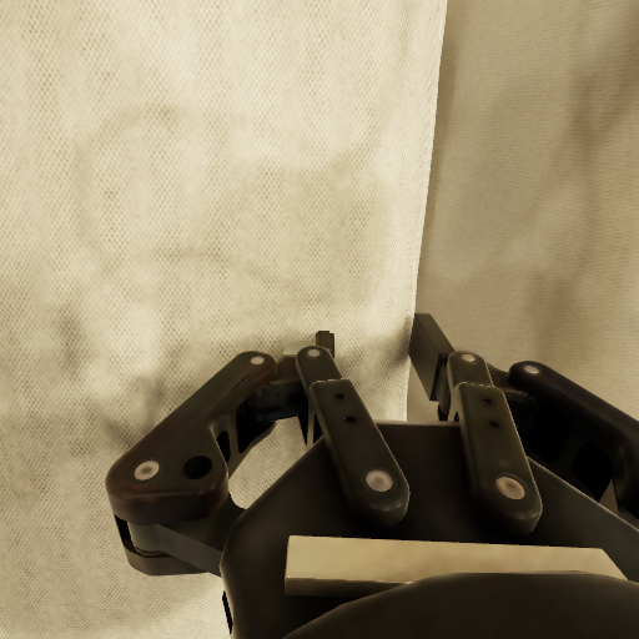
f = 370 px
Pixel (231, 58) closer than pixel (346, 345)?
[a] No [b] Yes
[b] Yes
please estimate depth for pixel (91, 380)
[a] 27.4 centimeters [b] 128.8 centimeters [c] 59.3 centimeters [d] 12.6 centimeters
[d] 12.6 centimeters
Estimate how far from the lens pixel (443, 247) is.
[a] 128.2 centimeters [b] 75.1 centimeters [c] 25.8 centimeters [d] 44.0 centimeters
[d] 44.0 centimeters
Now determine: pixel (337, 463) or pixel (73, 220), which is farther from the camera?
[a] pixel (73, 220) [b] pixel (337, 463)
[a] pixel (73, 220)
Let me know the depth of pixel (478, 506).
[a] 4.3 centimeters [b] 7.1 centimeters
[b] 7.1 centimeters
